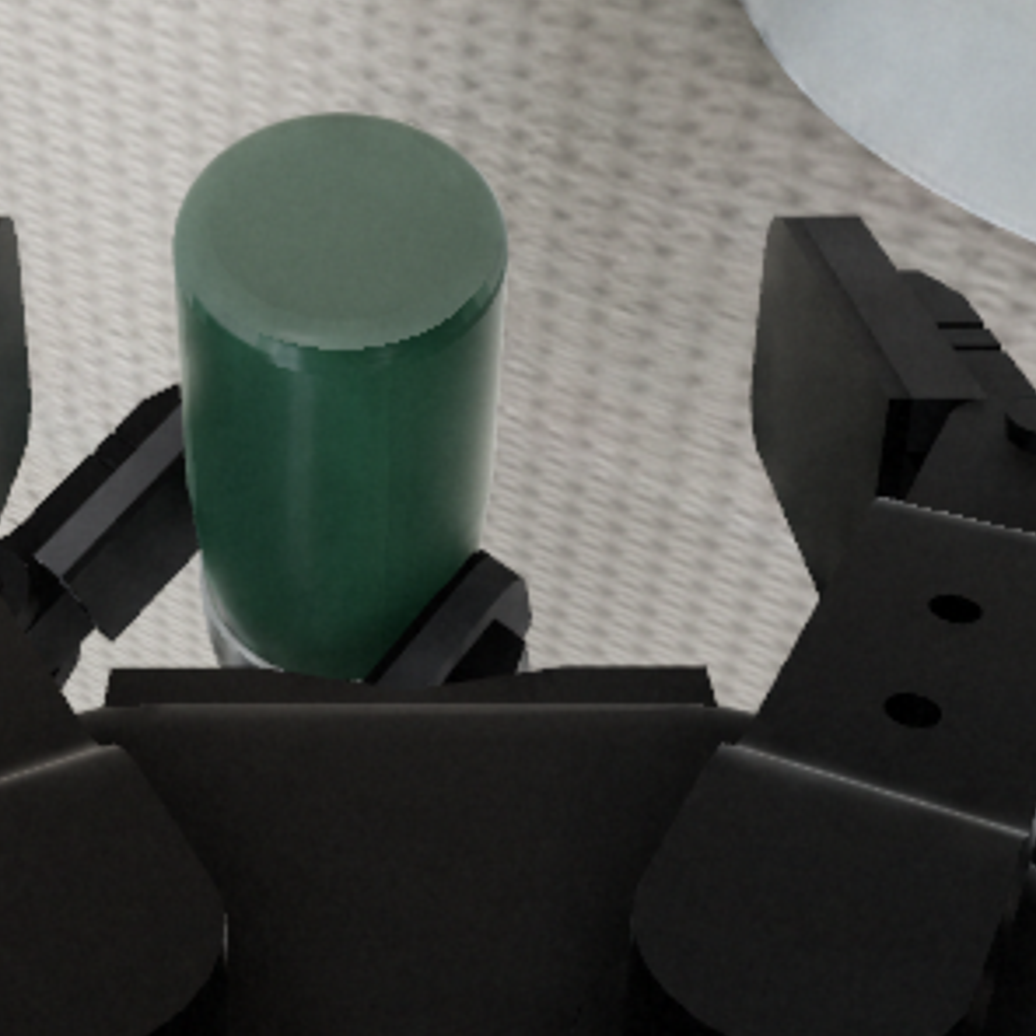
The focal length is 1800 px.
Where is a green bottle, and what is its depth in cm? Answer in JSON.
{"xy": [386, 425], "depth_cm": 19.1}
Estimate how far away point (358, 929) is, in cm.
7.5
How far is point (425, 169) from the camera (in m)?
0.196
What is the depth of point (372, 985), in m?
0.073
